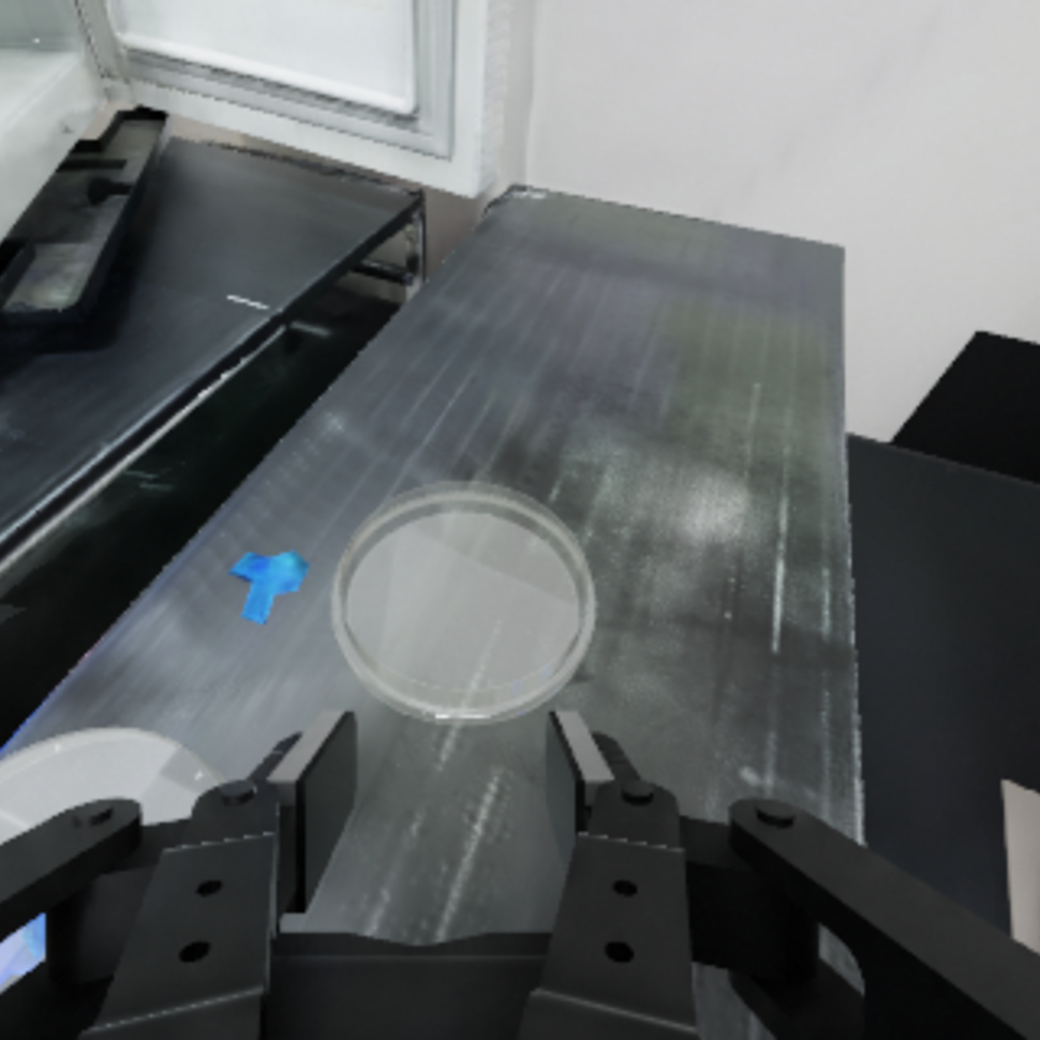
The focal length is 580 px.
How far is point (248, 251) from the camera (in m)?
0.386
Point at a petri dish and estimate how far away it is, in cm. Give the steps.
Pixel: (482, 602)
Edges: (332, 602), (593, 602)
Span in pixels = 593 - 332 = 261 px
Actual span: about 9.1 cm
Distance = focal length * actual span / span in pixels = 580 * 9.1 / 261 = 20.2 cm
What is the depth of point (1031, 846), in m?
0.311
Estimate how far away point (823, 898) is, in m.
0.067
